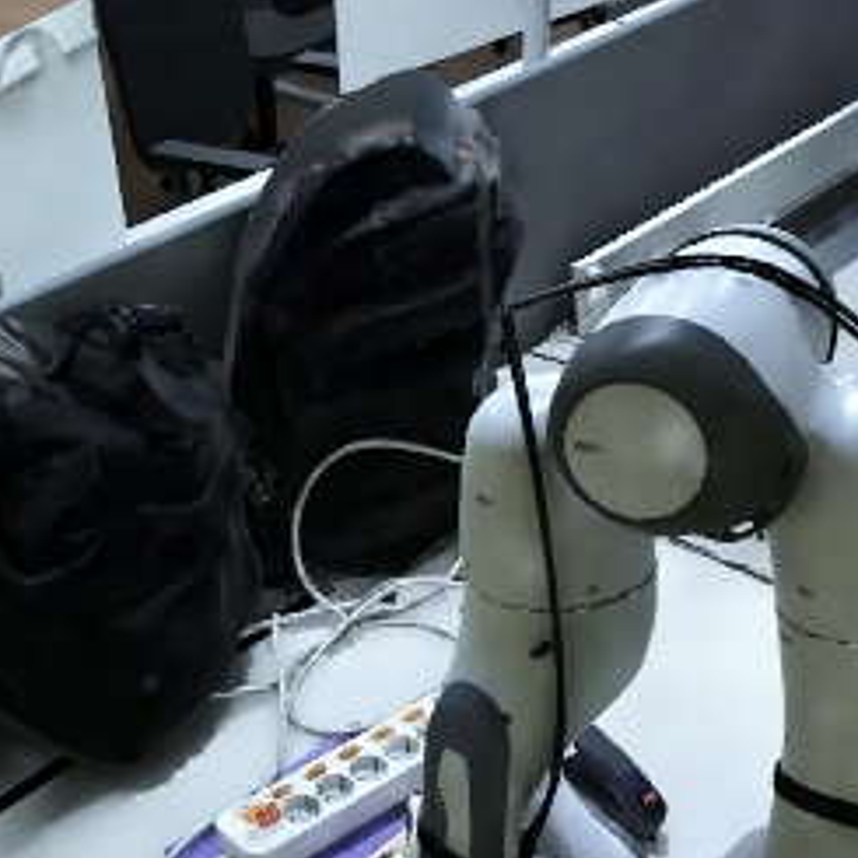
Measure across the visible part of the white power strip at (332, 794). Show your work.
Real size ≈ 7.9 cm
Endpoints: (313, 760), (351, 829)
Apparent size = √((351 - 313)² + (829 - 760)²) = 79 px
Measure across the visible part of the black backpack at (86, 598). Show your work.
Real size ≈ 44.9 cm
Endpoints: (84, 763), (91, 308)
Apparent size = √((91 - 84)² + (763 - 308)²) = 455 px
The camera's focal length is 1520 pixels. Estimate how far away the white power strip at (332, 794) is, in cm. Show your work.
Distance from the camera = focal length · real size / apparent size = 1520 · 7.9 / 79 = 152.0 cm
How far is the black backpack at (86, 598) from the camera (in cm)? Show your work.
Distance from the camera = focal length · real size / apparent size = 1520 · 44.9 / 455 = 150.0 cm
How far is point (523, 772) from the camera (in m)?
0.857
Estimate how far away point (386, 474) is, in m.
1.791
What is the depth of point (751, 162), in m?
2.435
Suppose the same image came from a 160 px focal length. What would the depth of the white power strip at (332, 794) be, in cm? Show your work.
Distance from the camera = focal length · real size / apparent size = 160 · 7.9 / 79 = 16.0 cm
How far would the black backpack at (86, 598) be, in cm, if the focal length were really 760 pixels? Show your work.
Distance from the camera = focal length · real size / apparent size = 760 · 44.9 / 455 = 75.0 cm
